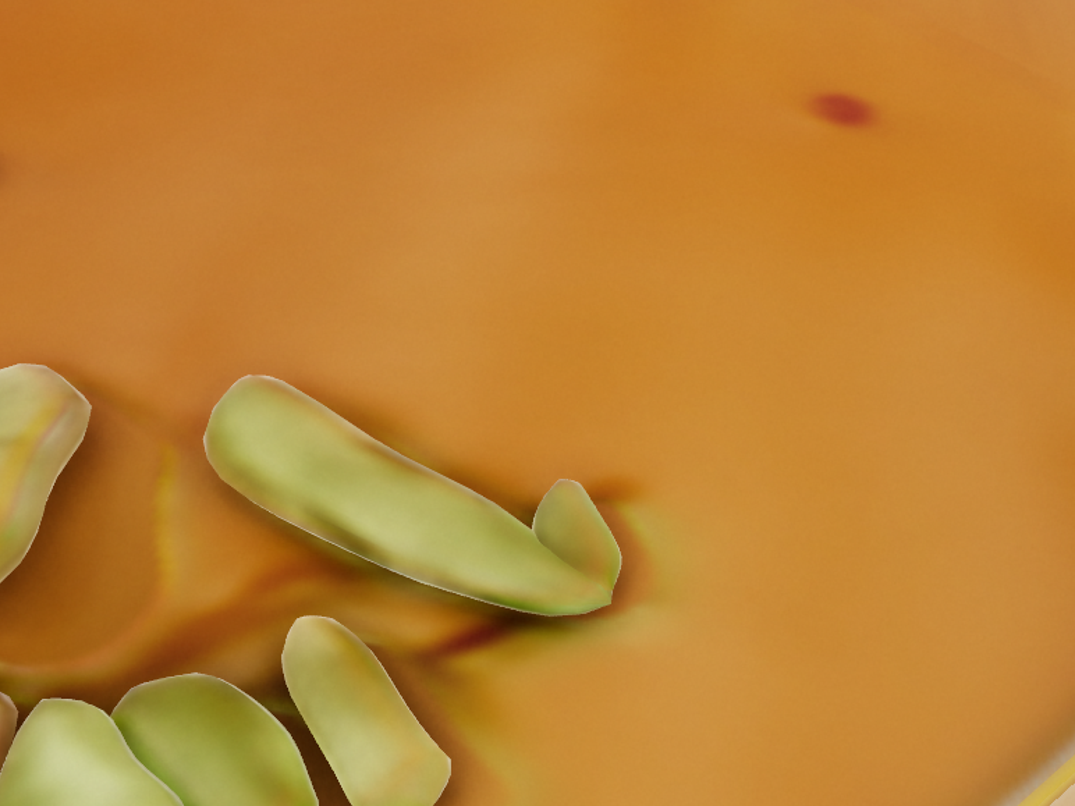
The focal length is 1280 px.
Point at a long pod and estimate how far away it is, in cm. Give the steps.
Pixel: (286, 476)
Endpoints: (206, 431), (618, 573)
Span in pixels = √((618 - 206)² + (573 - 431)²) = 436 px
True span ≈ 4.7 cm
Distance = focal length × true span / span in pixels = 1280 × 4.7 / 436 = 13.8 cm
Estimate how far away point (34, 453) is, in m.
0.13
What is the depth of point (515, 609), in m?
0.13
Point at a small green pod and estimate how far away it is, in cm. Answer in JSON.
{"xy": [355, 698], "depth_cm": 11.2}
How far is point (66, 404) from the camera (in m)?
0.14
